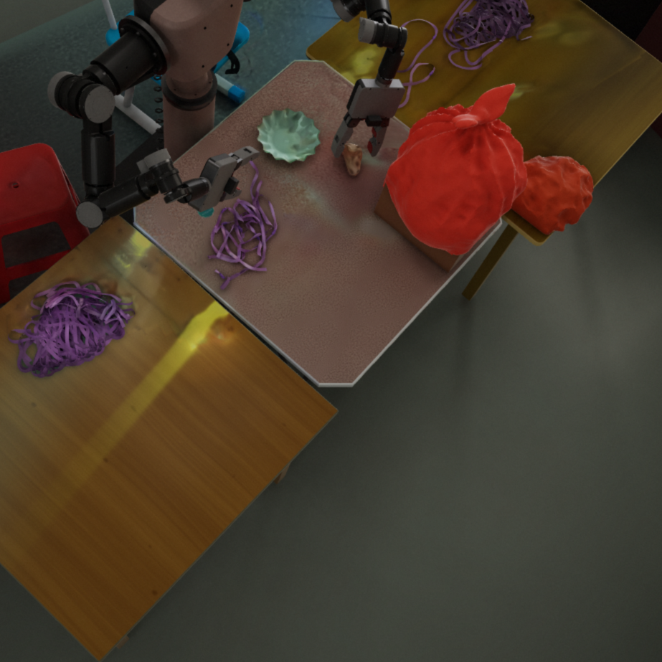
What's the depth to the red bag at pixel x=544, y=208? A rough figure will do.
About 2.8m.
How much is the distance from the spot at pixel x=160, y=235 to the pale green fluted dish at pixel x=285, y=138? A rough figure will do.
About 0.5m.
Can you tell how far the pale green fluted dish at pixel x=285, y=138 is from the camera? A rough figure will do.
About 2.8m.
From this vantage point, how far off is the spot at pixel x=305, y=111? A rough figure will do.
About 2.9m.
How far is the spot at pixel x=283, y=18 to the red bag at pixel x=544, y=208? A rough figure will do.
About 1.7m.
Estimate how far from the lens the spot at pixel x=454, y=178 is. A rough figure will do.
About 2.4m.
